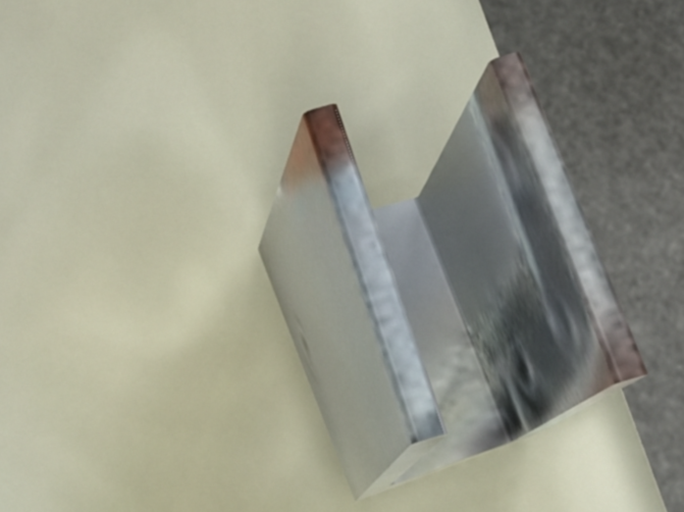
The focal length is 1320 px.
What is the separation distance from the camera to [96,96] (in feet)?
0.673

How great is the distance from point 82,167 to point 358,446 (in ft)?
0.212

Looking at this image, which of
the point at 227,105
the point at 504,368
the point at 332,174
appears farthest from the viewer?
the point at 227,105

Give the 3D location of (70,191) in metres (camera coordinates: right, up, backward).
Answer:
(-0.041, 0.010, -0.201)

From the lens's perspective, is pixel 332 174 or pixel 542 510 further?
pixel 542 510

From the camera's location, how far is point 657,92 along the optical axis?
1061 mm

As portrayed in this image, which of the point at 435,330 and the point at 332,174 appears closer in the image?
the point at 332,174

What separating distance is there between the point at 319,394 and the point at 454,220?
3.3cm

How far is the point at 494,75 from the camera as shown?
14.6 centimetres

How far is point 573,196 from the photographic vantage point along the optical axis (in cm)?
14.3

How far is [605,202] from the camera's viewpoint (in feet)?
3.402

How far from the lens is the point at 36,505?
19.1 cm

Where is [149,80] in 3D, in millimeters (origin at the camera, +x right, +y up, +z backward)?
(-30, 27, -206)

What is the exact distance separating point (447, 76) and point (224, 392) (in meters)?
0.061

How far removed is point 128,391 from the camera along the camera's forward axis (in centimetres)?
19.5

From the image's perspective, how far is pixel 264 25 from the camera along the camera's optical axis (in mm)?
209
